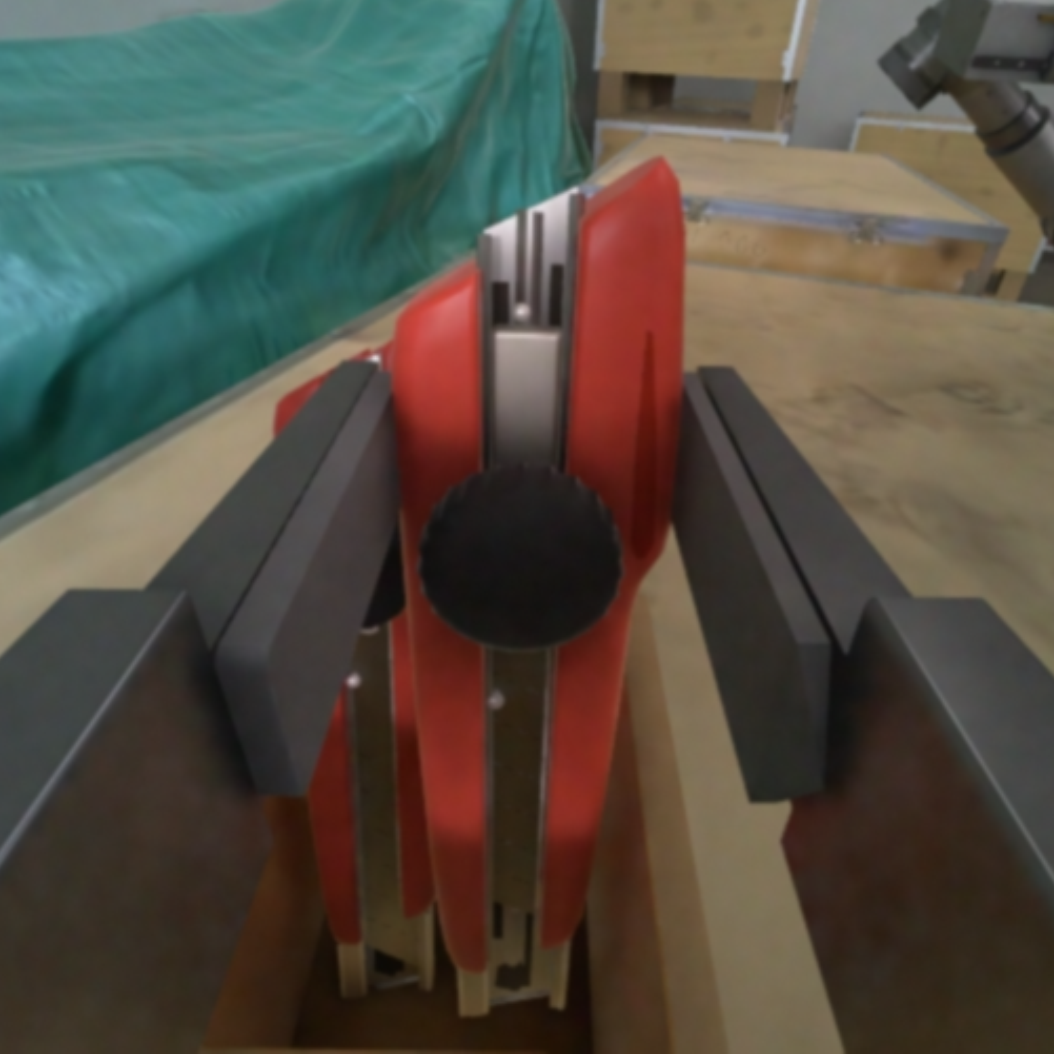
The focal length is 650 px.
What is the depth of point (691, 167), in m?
1.331
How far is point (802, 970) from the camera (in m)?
0.164
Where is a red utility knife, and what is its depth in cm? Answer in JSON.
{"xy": [529, 510], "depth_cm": 6.4}
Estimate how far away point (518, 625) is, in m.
0.069
